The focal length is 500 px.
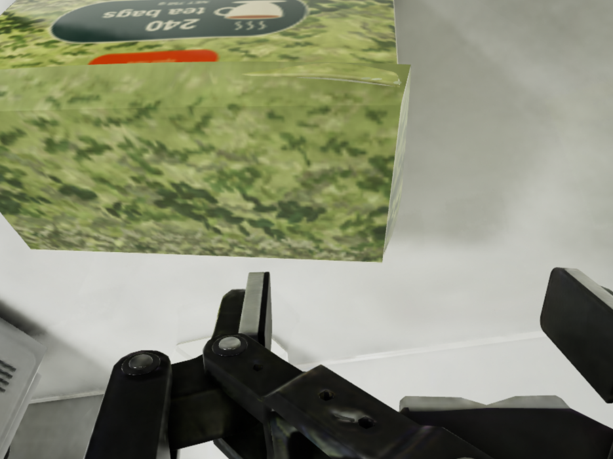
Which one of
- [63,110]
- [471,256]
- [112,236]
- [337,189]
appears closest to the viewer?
[63,110]

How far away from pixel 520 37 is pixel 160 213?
264 millimetres

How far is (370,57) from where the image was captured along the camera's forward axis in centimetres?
24.7

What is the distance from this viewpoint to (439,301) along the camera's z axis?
574 millimetres

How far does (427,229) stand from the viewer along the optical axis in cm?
48.6

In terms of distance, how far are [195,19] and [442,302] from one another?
1.373 feet

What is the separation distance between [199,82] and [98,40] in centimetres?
8.0

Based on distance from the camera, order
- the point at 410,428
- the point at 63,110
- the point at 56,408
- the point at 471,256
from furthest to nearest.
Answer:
the point at 56,408
the point at 471,256
the point at 63,110
the point at 410,428

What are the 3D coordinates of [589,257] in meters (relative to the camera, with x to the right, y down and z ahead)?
(0.277, 0.027, 0.498)

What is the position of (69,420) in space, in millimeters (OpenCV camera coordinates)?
(-424, 342, 857)

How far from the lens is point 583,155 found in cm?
40.8

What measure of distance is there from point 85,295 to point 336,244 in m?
0.443

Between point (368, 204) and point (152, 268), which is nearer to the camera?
point (368, 204)

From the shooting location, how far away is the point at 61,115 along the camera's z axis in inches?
9.40

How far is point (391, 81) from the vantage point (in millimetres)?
235

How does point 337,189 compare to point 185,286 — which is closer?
point 337,189

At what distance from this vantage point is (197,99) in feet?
0.772

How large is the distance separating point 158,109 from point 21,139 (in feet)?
0.263

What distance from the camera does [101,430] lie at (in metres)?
0.084

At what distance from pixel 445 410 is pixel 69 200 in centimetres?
26.9

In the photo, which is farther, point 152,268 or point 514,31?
point 152,268

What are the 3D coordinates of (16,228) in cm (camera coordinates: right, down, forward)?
(-19.7, -0.1, 32.6)

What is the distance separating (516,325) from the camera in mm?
598
